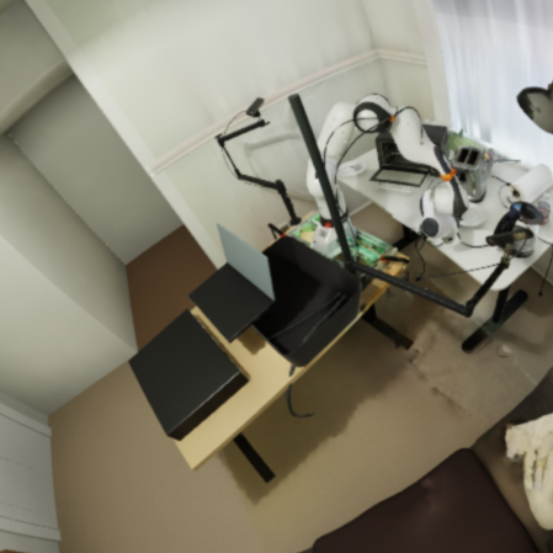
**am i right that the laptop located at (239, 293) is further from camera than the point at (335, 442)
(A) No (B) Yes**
(A)

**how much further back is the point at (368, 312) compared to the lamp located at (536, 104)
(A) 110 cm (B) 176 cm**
(A)

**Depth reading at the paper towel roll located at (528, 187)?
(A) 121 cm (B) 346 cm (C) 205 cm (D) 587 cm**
(A)

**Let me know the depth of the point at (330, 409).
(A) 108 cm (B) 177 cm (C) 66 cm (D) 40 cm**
(B)

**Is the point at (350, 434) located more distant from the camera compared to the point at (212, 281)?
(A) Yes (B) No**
(A)

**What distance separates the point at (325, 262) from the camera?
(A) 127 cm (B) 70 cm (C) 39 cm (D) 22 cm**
(A)

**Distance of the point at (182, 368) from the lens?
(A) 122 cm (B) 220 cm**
(A)

